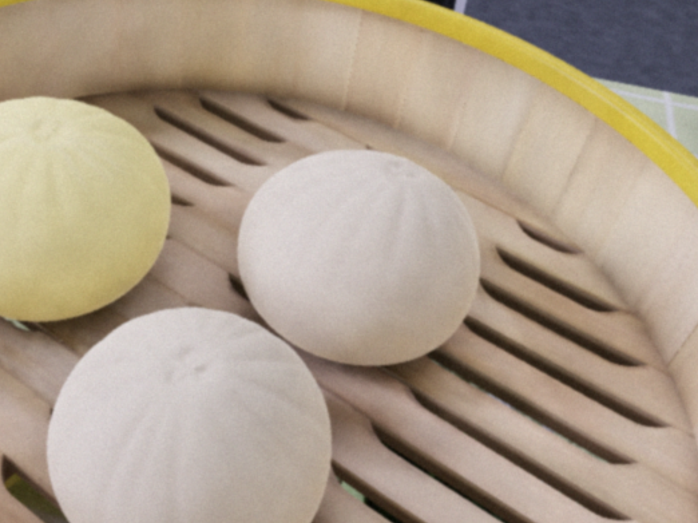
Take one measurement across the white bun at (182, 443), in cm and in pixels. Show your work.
True size ≈ 4.8 cm
Endpoints: (60, 394), (320, 498)
Size in pixels = √((320 - 60)² + (498 - 394)²) = 280 px
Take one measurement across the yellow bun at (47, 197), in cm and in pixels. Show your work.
True size ≈ 4.9 cm
Endpoints: (47, 97), (47, 320)
Size in pixels = 320 - 97 = 223 px
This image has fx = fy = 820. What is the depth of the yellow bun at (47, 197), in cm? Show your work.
Distance = focal length × true size / size in pixels = 820 × 4.9 / 223 = 18.0 cm
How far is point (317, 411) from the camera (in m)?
0.142
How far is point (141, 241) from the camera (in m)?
0.175
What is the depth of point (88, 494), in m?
0.130
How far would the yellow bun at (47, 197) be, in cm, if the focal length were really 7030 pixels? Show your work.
Distance = focal length × true size / size in pixels = 7030 × 4.9 / 223 = 154.5 cm
